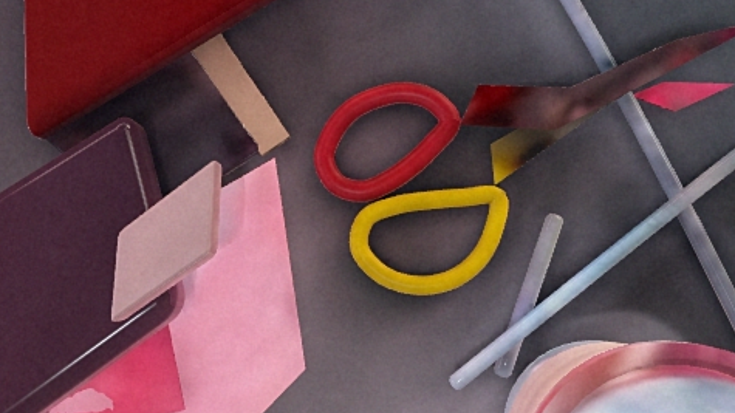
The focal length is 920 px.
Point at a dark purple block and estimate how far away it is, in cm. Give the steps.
Position in the image: (64, 279)
Edges: (0, 193), (121, 358)
Apparent size = √((121 - 0)² + (358 - 193)²) = 205 px
Actual size ≈ 9.8 cm
Distance = focal length · actual size / apparent size = 920 · 9.8 / 205 = 44.0 cm
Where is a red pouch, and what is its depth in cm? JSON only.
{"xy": [144, 0], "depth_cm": 45.8}
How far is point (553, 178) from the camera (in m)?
0.442
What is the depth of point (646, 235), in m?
0.419
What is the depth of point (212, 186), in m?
0.410
